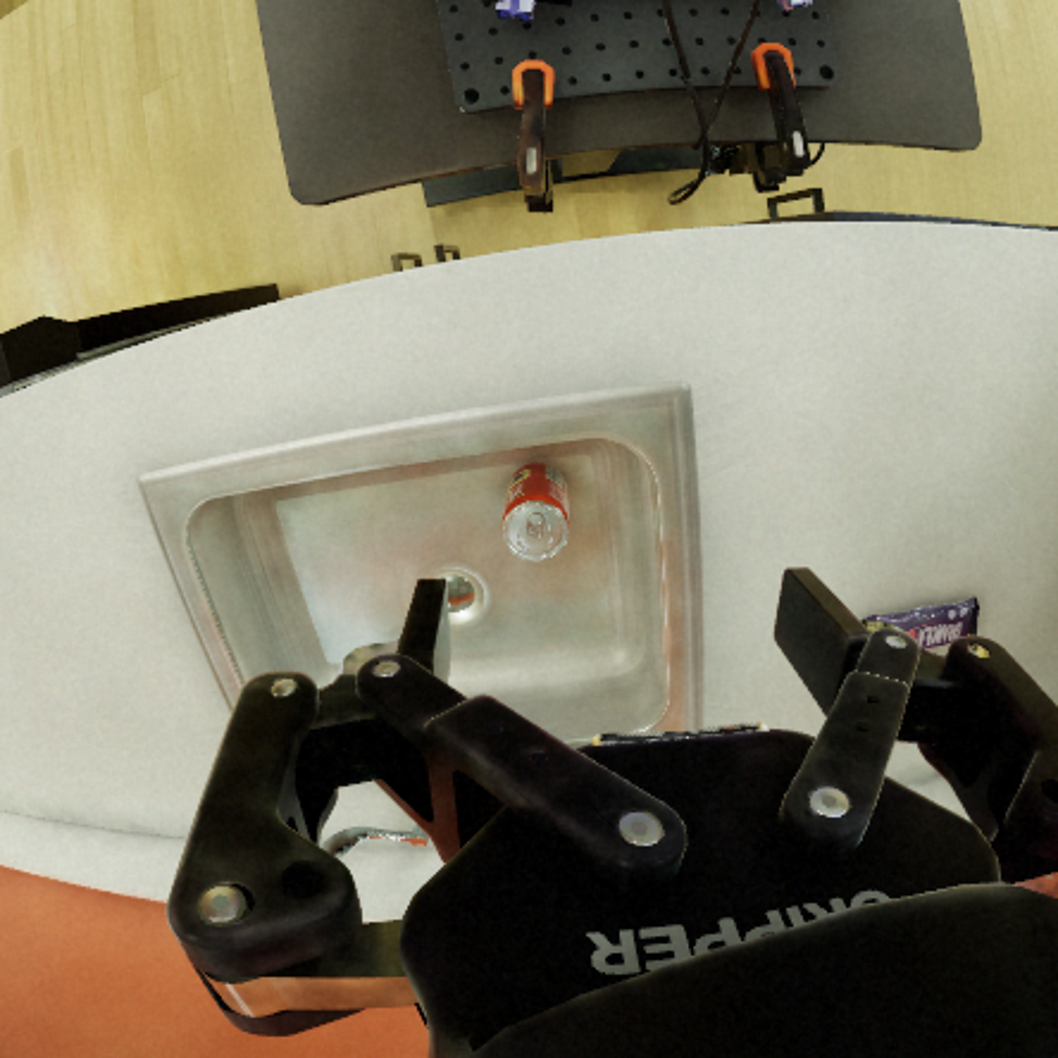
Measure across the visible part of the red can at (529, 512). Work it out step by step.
Physical size ≈ 5.4 cm
Opposite edges: (502, 512), (568, 512)
Apparent size = 568 − 502 = 66 px
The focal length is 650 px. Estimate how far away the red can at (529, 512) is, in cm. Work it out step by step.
Distance from the camera = focal length × physical size ÷ apparent size = 650 × 5.4 ÷ 66 = 53.2 cm
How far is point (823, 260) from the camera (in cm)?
40.8
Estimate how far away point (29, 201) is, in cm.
117.9
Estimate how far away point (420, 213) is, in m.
1.19
